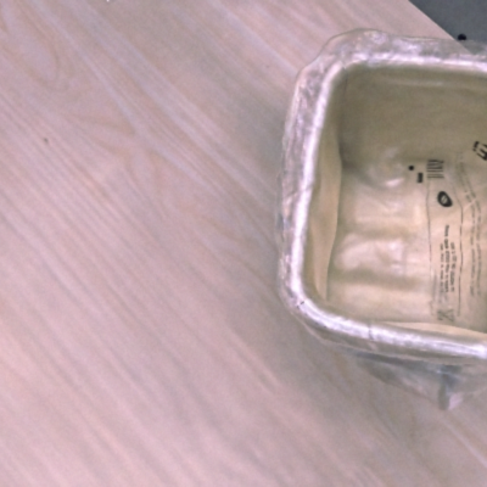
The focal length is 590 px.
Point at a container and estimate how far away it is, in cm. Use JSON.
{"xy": [458, 292], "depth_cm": 43.1}
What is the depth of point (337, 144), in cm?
42.0
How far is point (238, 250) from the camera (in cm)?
46.5
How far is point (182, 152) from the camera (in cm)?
48.5
